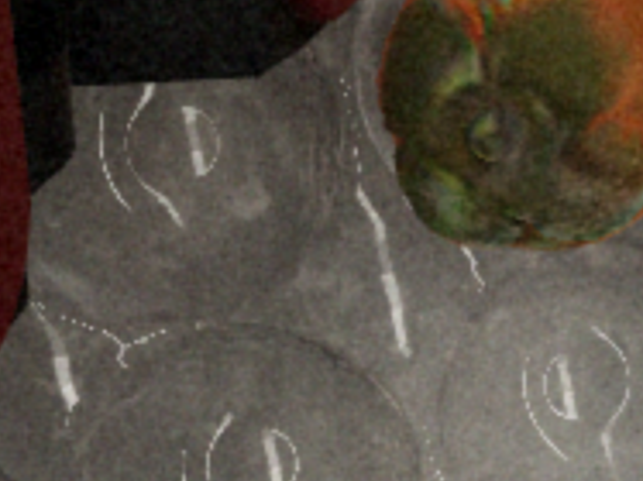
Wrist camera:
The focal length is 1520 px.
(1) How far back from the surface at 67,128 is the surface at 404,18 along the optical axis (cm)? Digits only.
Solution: 5.3
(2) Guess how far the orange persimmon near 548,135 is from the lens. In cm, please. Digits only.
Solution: 16.5
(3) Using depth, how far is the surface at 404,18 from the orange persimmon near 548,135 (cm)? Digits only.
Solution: 2.2
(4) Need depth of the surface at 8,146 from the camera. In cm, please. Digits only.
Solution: 8.8
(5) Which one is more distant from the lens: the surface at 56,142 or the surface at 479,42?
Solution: surface at 479,42
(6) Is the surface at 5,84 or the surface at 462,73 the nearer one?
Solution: surface at 5,84
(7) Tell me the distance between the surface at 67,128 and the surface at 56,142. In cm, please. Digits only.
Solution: 0.2
